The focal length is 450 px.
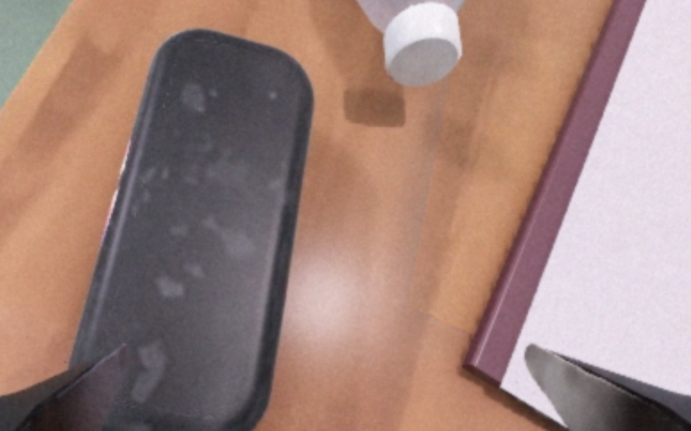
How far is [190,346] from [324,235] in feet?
0.276

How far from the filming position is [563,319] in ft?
0.671

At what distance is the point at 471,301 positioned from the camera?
20.5 centimetres

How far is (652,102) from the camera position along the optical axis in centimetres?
27.8

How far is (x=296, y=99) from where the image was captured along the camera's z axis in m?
0.173

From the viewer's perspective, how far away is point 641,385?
0.248 feet

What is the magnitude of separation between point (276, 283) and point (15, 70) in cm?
108.6

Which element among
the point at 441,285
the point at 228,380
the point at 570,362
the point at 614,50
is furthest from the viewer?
the point at 614,50

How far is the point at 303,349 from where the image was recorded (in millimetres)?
171

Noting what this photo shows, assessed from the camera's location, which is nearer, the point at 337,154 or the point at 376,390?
the point at 376,390

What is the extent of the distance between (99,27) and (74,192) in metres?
0.079

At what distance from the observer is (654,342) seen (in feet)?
0.706

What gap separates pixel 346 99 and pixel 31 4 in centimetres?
111.9

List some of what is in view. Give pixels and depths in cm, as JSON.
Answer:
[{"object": "black glasses case", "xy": [237, 143], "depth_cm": 15.8}]

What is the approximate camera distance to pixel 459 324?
19.8 cm

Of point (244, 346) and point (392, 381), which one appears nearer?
point (244, 346)

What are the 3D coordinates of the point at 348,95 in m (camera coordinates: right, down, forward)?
(-0.002, -0.053, 0.229)

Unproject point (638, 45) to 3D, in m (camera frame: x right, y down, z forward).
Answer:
(0.156, -0.087, 0.293)
